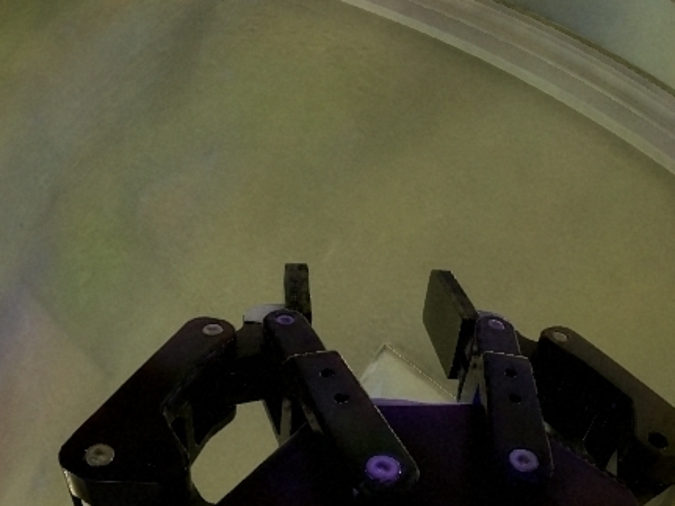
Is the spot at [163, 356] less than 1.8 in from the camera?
No

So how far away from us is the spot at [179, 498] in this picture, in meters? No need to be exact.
0.07 m

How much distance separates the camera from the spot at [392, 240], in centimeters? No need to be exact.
40 cm

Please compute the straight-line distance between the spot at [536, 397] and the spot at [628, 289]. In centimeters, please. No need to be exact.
30 cm

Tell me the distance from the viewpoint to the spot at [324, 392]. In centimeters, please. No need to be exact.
9 cm

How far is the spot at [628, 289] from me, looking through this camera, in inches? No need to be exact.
13 in

